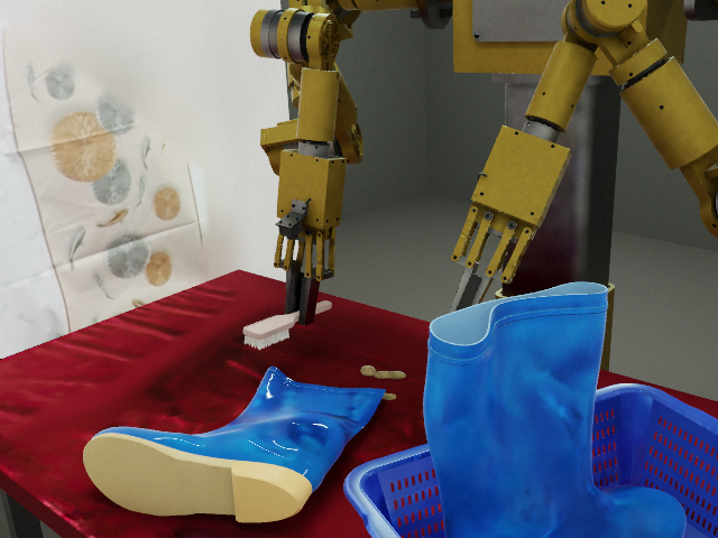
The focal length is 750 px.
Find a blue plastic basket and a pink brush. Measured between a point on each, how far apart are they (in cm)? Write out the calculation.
Blue plastic basket: pixel (636, 426), depth ≈ 76.1 cm
Pink brush: pixel (268, 330), depth ≈ 99.6 cm
Offset in the image plane ≈ 41.1 cm
Depth offset = 99.6 - 76.1 = 23.5 cm
Total distance = sqrt(offset in the image plane^2 + depth offset^2) = sqrt(41.1^2 + 23.5^2) = 47.3 cm
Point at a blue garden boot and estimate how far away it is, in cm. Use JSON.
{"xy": [480, 419], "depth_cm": 55.8}
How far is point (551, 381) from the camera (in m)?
0.592
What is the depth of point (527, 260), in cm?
123.8
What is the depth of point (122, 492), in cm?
77.9
